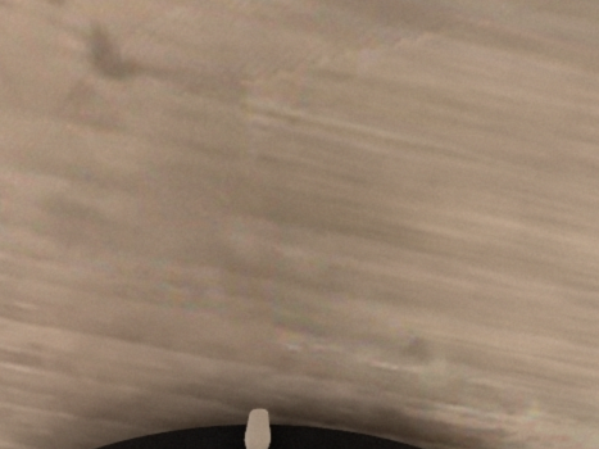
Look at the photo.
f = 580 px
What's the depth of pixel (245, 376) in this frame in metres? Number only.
0.194

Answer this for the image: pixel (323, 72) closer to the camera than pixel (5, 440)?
yes

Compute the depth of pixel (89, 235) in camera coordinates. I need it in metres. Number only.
0.174

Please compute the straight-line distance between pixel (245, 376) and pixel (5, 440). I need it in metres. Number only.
0.093

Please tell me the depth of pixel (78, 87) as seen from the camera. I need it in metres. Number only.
0.159

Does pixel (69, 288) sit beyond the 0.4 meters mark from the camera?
no

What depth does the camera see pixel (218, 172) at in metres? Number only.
0.169

